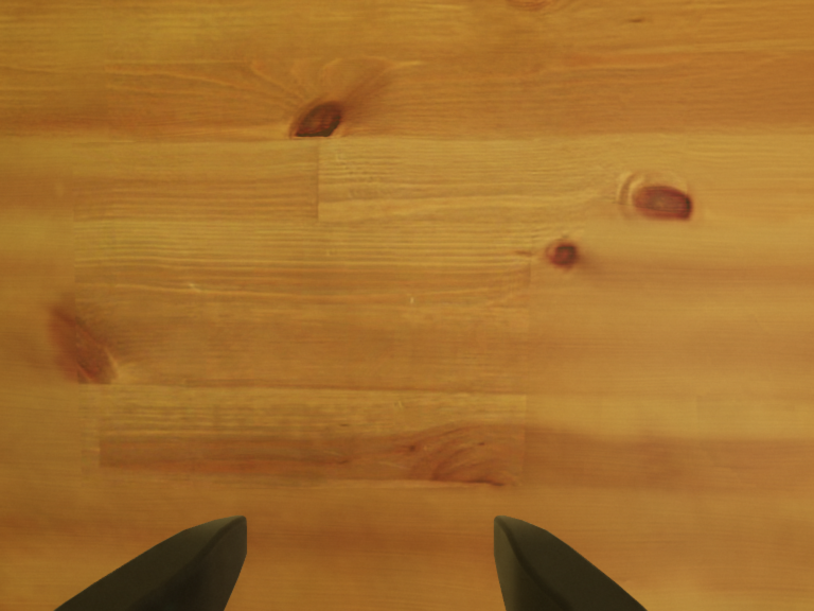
tool-frame up/down offset to the point at [99, 121]: 18.1 cm up
tool-frame up/down offset to the point at [68, 426]: 0.6 cm up
tool-frame up/down offset to the point at [136, 396]: 2.3 cm up
L/R of the point at [68, 426] w.r.t. gripper: left
axial distance tip to the point at [68, 426]: 11.5 cm
